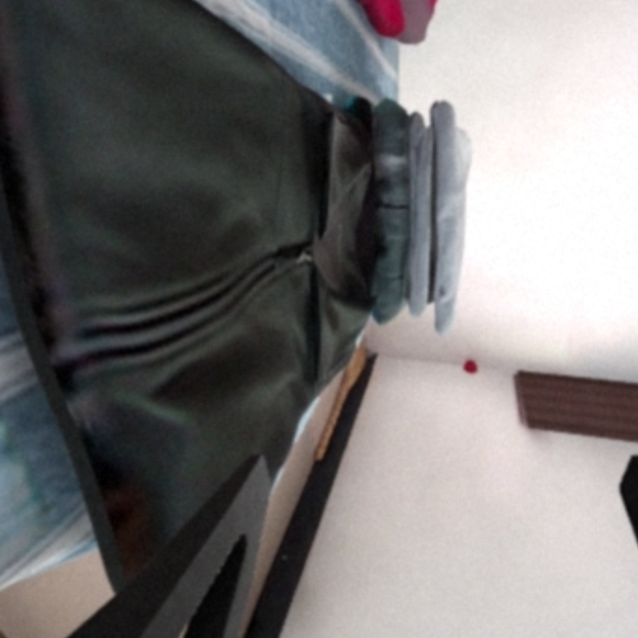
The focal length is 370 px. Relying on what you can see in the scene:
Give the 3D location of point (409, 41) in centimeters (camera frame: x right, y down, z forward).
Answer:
(15.5, -45.3, 50.3)

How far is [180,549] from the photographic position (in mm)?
76

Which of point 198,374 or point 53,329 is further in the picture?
point 198,374

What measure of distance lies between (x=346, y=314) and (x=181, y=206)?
0.750 ft

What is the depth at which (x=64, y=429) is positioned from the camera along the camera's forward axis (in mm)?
152

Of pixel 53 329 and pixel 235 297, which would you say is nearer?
pixel 53 329

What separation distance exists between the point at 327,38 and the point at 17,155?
33.9cm

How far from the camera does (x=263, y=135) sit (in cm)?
21.4

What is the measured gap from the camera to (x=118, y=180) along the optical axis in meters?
0.14

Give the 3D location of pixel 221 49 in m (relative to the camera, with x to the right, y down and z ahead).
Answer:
(-0.042, -0.132, 0.171)

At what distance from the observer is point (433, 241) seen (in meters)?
0.41

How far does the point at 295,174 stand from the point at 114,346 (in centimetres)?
16.6

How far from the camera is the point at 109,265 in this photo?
0.450ft

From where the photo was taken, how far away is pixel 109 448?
148mm

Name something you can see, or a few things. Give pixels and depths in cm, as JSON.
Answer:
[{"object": "dark folded zip jacket", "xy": [152, 329], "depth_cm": 15.3}, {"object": "dark gray folded garment", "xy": [390, 172], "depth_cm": 39.2}]

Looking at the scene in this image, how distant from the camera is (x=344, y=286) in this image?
393 mm

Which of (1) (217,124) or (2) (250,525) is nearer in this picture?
(2) (250,525)
